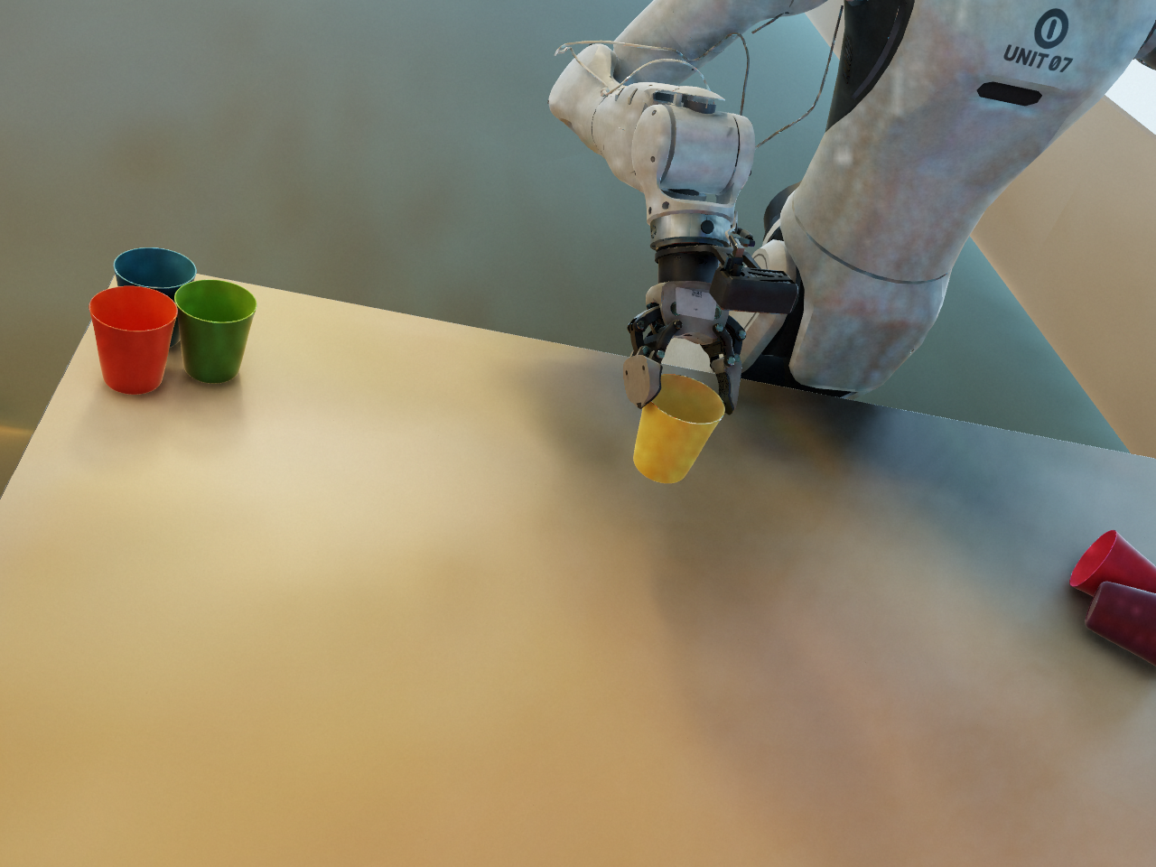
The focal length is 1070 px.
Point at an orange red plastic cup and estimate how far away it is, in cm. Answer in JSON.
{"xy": [144, 331], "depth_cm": 99.0}
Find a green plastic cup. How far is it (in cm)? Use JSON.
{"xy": [209, 335], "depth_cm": 103.9}
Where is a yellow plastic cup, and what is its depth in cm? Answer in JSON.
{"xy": [685, 428], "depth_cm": 97.5}
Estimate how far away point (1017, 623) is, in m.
1.124
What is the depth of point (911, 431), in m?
1.378
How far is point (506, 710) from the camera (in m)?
0.865
